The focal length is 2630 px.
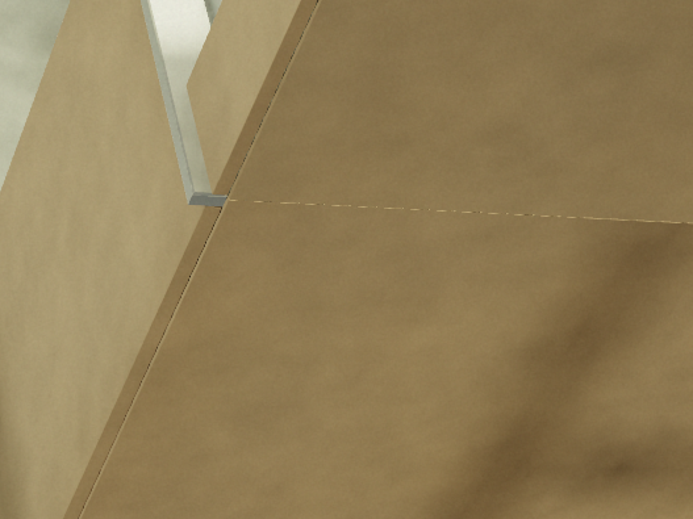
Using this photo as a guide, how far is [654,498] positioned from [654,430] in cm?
8.9

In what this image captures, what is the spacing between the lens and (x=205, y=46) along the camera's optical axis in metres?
1.445

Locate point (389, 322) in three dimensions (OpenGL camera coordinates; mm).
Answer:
(26, -37, -1554)

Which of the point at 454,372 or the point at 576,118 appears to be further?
the point at 454,372

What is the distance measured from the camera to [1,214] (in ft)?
5.943

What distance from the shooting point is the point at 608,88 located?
1.423m

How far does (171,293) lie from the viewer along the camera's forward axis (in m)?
1.490

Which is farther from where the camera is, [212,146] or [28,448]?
[28,448]

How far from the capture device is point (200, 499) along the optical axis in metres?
1.665

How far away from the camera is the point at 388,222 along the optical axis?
1476 millimetres

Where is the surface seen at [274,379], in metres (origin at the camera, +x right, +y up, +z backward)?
(-0.043, -0.072, -1.575)

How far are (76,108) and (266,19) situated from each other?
32.6cm

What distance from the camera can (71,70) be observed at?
65.87 inches

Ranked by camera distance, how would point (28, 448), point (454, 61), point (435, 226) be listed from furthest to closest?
point (28, 448) > point (435, 226) > point (454, 61)

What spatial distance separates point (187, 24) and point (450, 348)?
0.258 metres

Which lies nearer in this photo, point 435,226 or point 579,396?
point 435,226

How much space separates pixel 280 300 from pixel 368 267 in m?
0.054

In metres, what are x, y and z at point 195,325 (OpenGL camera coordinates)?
(-0.087, -0.038, -1.514)

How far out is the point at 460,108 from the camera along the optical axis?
140.9cm

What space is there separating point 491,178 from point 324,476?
0.295 meters

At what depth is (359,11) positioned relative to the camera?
4.361 ft

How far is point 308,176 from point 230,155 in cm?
4.9

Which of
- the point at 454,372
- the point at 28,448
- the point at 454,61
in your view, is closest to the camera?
the point at 454,61
